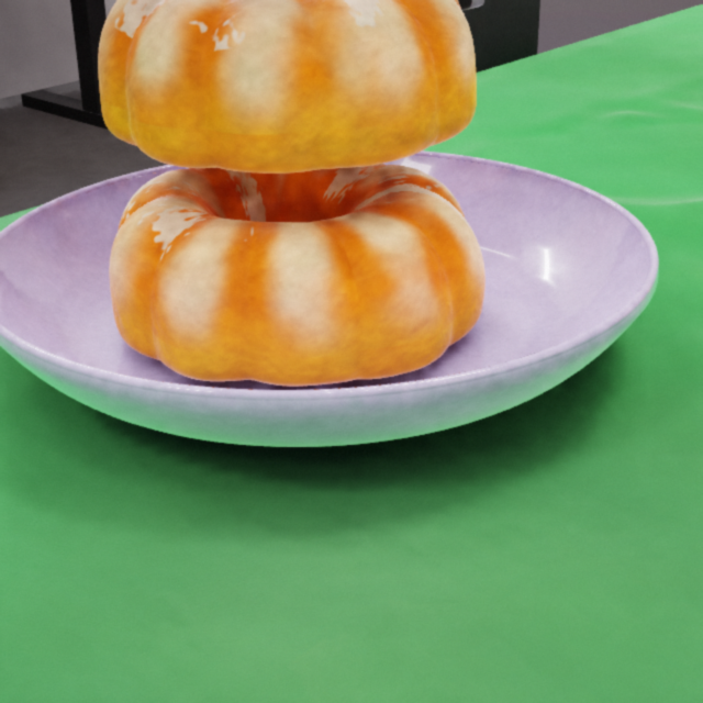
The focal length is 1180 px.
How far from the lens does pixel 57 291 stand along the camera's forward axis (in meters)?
0.375

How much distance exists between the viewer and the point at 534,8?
33.60 inches

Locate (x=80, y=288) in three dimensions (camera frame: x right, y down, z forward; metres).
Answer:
(-0.088, -0.020, 0.384)

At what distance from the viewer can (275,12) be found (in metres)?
0.293

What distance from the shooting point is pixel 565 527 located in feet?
0.914

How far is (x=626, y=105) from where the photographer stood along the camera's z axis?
0.619 m

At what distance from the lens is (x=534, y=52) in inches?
34.25

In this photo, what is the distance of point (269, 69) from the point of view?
28.9cm

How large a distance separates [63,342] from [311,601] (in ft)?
0.439

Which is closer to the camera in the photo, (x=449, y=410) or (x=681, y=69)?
(x=449, y=410)

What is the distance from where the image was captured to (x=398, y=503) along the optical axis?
0.948ft

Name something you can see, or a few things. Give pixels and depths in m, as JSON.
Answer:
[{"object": "orange bread", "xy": [199, 304], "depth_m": 0.313}]

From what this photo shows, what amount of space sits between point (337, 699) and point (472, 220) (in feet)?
0.755

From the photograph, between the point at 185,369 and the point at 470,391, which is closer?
the point at 470,391

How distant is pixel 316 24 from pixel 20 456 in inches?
5.31

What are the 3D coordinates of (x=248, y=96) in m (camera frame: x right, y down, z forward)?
(-0.025, -0.063, 0.291)

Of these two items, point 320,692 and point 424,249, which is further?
point 424,249

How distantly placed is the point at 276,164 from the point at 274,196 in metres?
0.070
